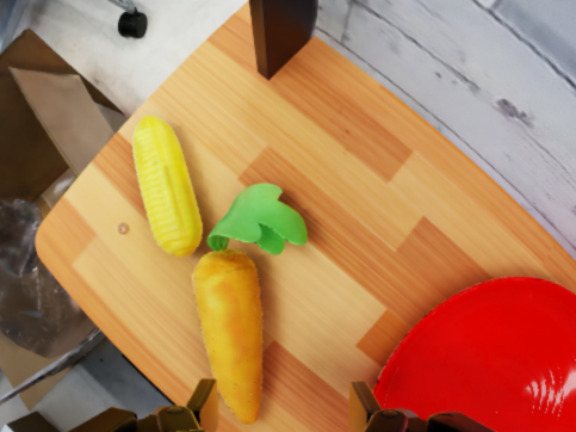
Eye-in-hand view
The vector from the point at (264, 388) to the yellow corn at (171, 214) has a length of 12.1 cm.
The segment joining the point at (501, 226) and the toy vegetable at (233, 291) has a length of 17.7 cm.
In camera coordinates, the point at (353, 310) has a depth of 25.2 cm.
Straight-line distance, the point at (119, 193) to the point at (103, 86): 76.5 cm.
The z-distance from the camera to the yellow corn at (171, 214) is 23.0 cm.
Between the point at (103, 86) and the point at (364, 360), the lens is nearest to the point at (364, 360).
